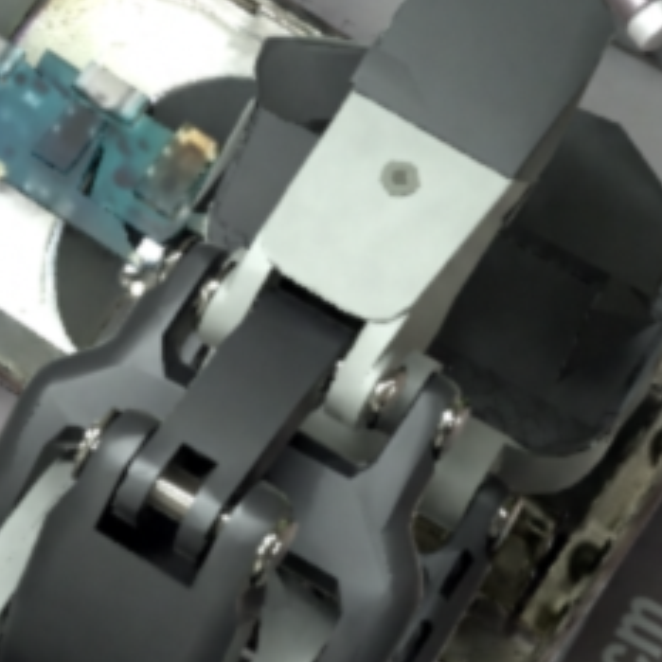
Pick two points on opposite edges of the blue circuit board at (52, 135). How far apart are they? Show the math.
True span ≈ 2.2 cm
Opposite edges: (17, 192), (96, 65)
Apparent span = √((96 − 17)² + (192 − 65)²) = 150 px
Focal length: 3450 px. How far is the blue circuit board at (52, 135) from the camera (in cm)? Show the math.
Distance from the camera = focal length × true span ÷ apparent span = 3450 × 2.2 ÷ 150 = 50.6 cm
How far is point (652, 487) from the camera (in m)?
0.486
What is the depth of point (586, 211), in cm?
43.4
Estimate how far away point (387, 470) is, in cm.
37.5
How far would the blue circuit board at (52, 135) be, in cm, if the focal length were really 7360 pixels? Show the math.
Distance from the camera = focal length × true span ÷ apparent span = 7360 × 2.2 ÷ 150 = 107.9 cm
